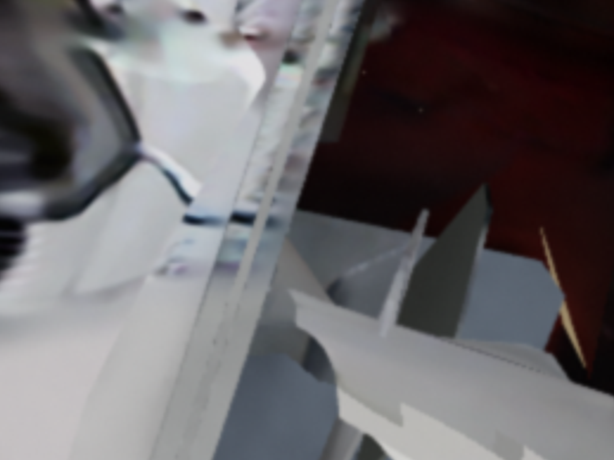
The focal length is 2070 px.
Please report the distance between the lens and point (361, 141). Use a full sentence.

Seen from the camera, point (361, 141) lies at a depth of 209 centimeters.

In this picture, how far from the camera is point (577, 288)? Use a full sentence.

Seen from the camera, point (577, 288) lies at a depth of 212 centimeters.

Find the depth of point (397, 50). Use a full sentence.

From the viewpoint of this photo, point (397, 50) is 209 centimeters away.

